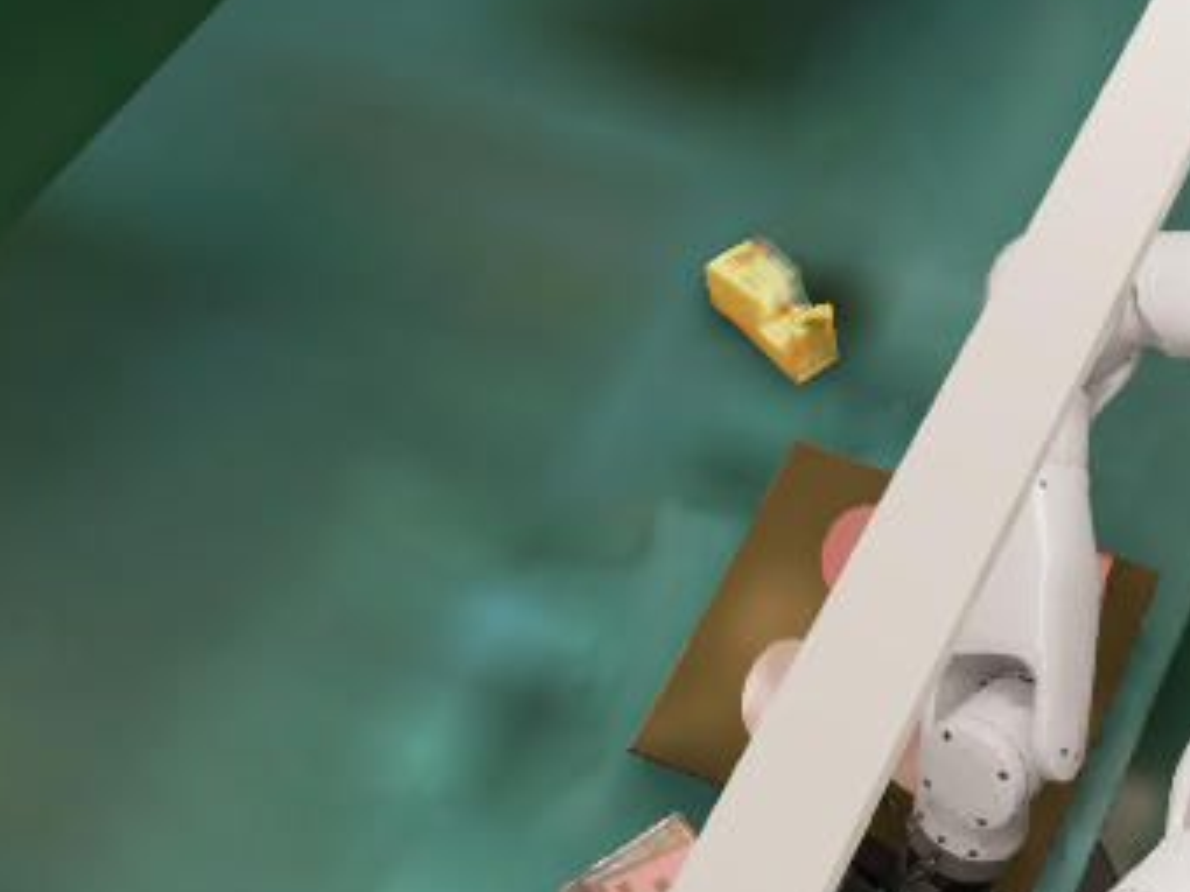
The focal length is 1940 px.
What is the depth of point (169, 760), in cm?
165.4
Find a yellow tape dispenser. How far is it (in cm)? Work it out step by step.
Pixel: (768, 285)
Edges: (724, 255), (832, 363)
Span in the image = √((832 − 724)² + (363 − 255)²) = 153 px
Real span ≈ 14.9 cm
Depth = focal length × real span ÷ span in the image = 1940 × 14.9 ÷ 153 = 188.9 cm
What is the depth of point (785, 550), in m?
1.686
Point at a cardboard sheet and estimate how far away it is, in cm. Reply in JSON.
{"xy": [768, 571], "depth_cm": 167.3}
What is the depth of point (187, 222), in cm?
200.9
